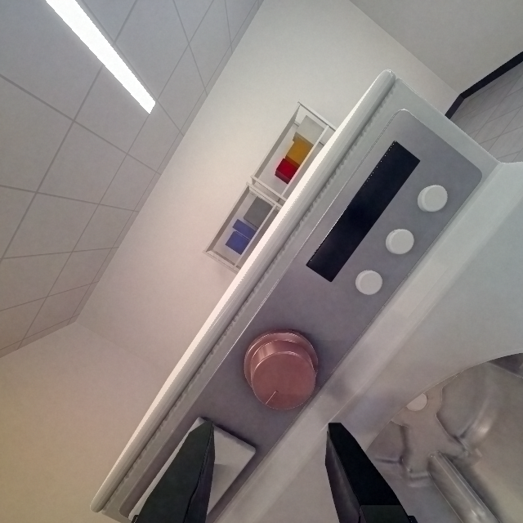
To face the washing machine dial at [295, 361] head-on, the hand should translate 0.6 inches right and 1.0 inches up.
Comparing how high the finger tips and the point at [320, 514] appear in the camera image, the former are higher.
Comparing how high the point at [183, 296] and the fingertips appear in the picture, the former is higher.
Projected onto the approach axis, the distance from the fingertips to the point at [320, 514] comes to 0.7 inches.
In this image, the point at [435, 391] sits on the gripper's right.
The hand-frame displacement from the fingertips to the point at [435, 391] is 8.1 inches right, 3.6 inches down and 4.9 inches forward.
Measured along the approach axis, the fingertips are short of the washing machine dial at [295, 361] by 0.7 inches.
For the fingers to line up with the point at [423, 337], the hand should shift 3.7 inches right.
